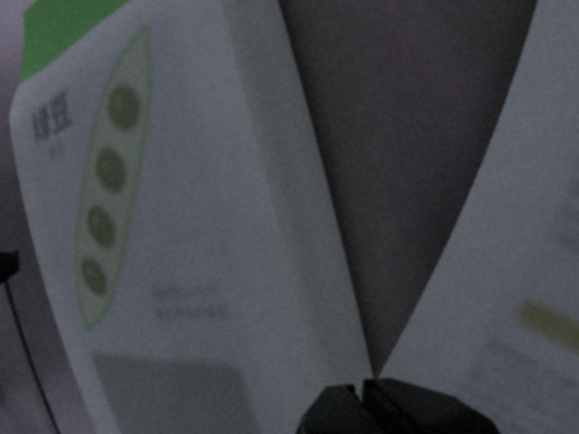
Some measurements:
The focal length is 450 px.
The camera is separated from the finished pack seen at x=198, y=250 by 0.127 m.
By my estimate, the spot at pixel x=520, y=7 is 0.101 m from the camera.
Looking at the spot at pixel x=490, y=81 and the spot at pixel x=116, y=244, what sits nearer the lens is the spot at pixel x=490, y=81.
